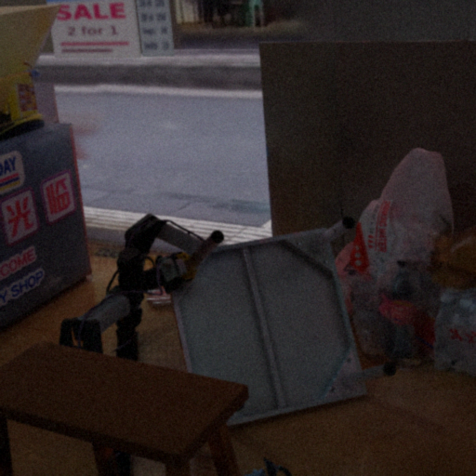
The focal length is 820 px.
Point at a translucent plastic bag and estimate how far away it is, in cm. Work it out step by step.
Location: (363, 288)
Edges: (367, 353), (378, 200)
Span in the image = √((378 − 367)² + (353 − 200)²) = 153 px
Physical span ≈ 48.8 cm
Depth = focal length × physical span ÷ span in the image = 820 × 48.8 ÷ 153 = 261.5 cm
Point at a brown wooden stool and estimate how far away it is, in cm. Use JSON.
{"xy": [129, 403], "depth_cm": 149.2}
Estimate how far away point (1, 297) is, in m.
2.931
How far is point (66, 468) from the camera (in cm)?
216.4
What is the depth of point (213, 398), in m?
1.485
